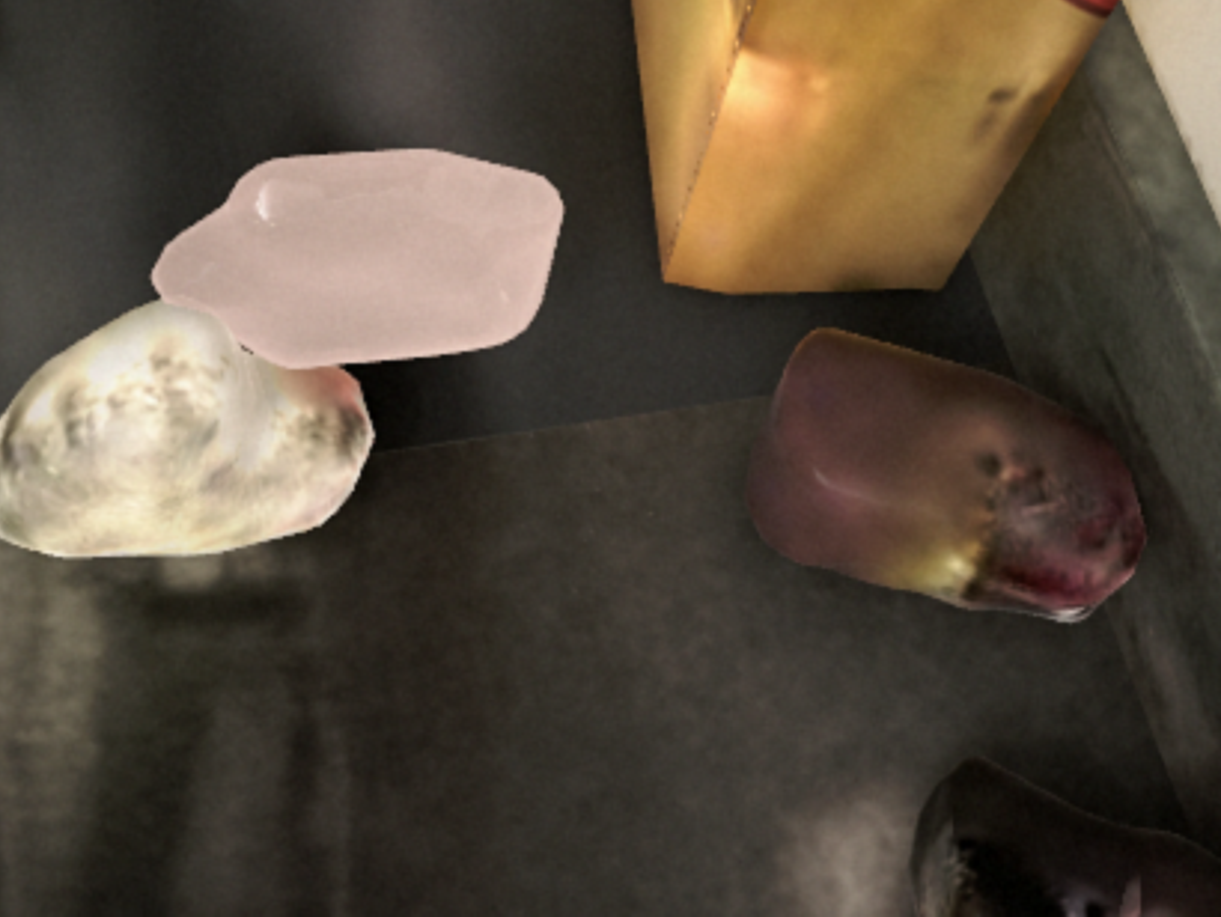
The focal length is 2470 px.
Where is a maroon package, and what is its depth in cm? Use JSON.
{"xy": [996, 462], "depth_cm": 64.5}
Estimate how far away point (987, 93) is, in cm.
65.6
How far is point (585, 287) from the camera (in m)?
0.71
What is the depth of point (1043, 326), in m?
0.71
